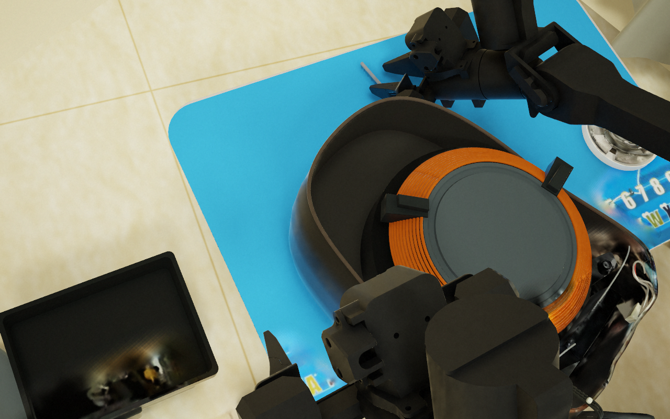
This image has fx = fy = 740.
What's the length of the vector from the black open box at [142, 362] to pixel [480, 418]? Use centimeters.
69.1 cm

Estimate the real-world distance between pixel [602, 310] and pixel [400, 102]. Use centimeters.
27.7 cm

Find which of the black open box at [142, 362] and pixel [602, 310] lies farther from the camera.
the black open box at [142, 362]

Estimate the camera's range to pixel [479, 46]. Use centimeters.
83.0 cm

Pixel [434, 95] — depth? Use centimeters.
85.9 cm

